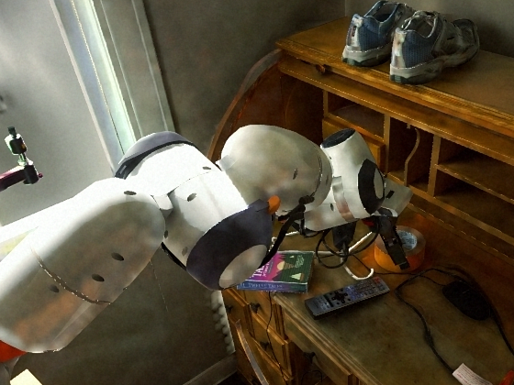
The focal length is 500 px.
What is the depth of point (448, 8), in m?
1.13
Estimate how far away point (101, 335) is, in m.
1.41
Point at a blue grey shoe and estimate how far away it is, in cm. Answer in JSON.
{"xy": [428, 55], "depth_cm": 92.5}
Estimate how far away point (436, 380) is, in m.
0.93
